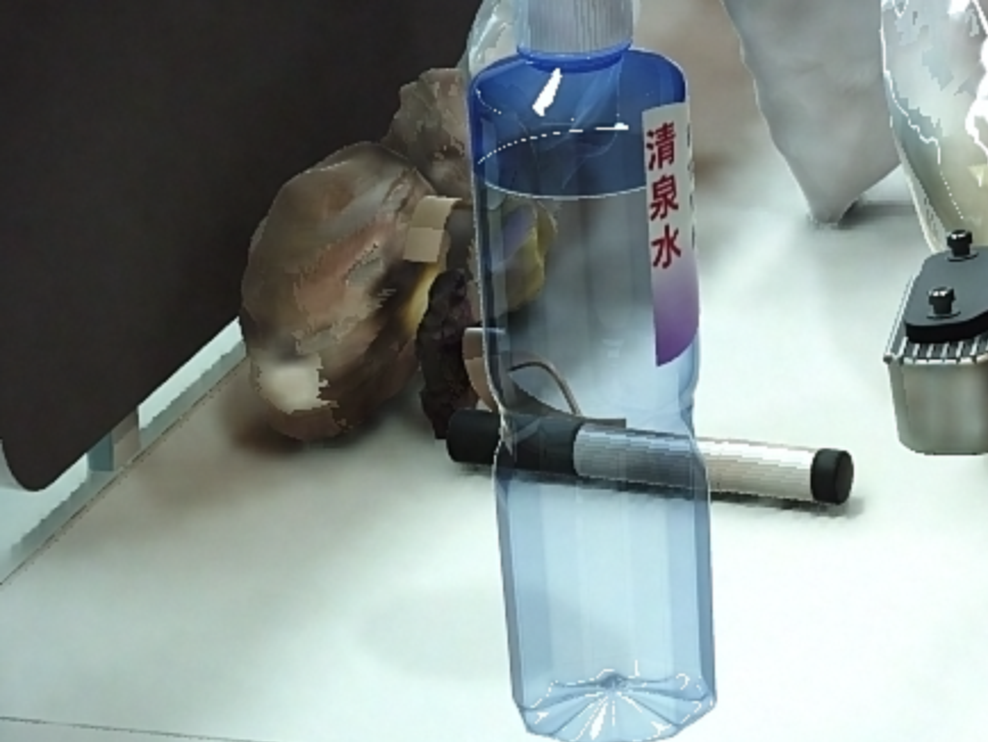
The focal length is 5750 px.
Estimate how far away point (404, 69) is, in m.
2.11
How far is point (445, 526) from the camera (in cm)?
185.6
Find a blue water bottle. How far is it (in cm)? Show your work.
Position in the image: (570, 431)
Edge pixels: (496, 401), (696, 387)
Size in the image = √((696 - 496)² + (401 - 387)²) = 200 px
Actual size ≈ 5.8 cm
Depth = focal length × actual size / size in the image = 5750 × 5.8 / 200 = 166.8 cm
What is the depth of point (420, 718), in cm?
172.1
